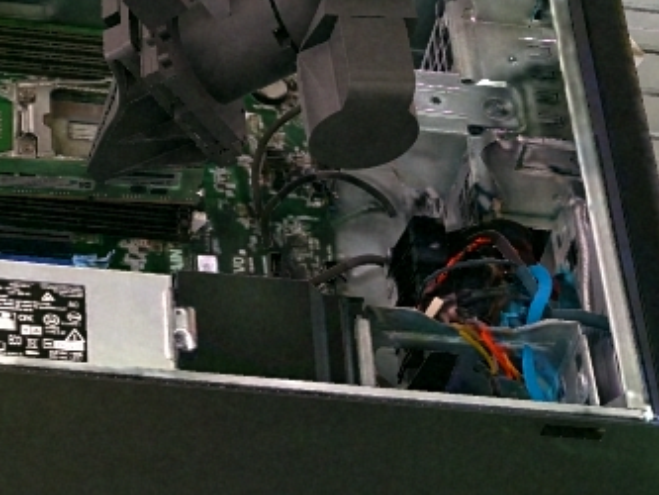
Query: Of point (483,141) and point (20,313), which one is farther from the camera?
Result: point (483,141)
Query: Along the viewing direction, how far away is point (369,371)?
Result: approx. 1.47 meters
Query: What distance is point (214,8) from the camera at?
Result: approx. 1.55 meters
